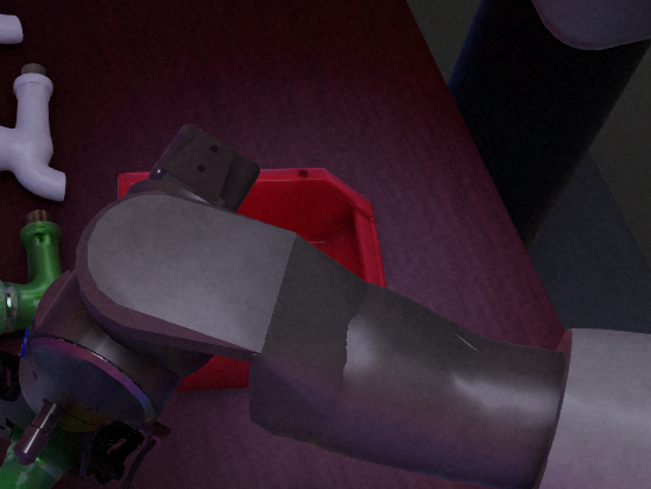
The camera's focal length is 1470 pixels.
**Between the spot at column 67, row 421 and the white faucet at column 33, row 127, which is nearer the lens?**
The spot at column 67, row 421.

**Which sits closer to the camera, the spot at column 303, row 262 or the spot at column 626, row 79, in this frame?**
The spot at column 303, row 262.

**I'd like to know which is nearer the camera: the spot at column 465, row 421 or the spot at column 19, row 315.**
The spot at column 465, row 421.

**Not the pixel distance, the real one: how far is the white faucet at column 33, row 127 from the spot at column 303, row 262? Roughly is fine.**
Around 51 cm.

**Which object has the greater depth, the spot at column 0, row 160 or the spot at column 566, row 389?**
The spot at column 0, row 160.

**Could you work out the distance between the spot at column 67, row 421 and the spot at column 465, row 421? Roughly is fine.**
Around 21 cm.

